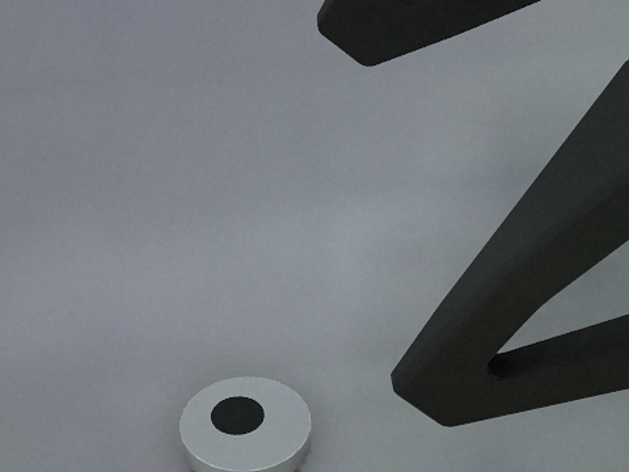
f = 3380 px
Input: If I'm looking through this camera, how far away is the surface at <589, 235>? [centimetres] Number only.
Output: 49.6
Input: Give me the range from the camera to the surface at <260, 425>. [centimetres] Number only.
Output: 63.6
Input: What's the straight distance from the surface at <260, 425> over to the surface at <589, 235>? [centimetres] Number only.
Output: 15.3
